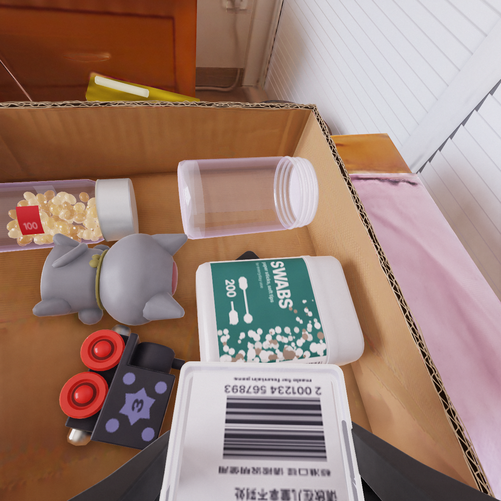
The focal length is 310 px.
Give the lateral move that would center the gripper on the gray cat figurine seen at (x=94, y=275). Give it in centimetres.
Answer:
Laterally, the gray cat figurine seen at (x=94, y=275) lies away from the gripper tips by 8.7 centimetres to the left.
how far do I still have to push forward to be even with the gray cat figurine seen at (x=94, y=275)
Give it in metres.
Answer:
The forward distance from the fingertips along the gripper's pointing direction to the gray cat figurine seen at (x=94, y=275) is 0.076 metres.
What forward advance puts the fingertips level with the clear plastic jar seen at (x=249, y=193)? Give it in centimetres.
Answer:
The forward distance from the fingertips along the gripper's pointing direction to the clear plastic jar seen at (x=249, y=193) is 10.8 centimetres.
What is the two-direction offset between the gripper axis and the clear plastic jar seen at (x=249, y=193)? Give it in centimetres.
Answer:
The alignment correction needed for the clear plastic jar seen at (x=249, y=193) in the end effector's frame is 0.3 centimetres to the left and 8.4 centimetres up.
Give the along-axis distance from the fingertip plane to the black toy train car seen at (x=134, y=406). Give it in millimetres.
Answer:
The fingertips would draw level with the black toy train car seen at (x=134, y=406) after a forward move of 46 millimetres.
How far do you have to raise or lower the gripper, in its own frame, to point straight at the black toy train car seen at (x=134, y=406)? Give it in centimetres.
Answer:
The gripper's vertical error to the black toy train car seen at (x=134, y=406), expressed in its own frame, is 1.9 centimetres down.
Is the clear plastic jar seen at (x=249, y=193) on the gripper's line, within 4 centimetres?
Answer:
nope
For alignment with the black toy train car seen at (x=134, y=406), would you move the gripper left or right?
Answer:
To reach the black toy train car seen at (x=134, y=406), the hand has to go left.
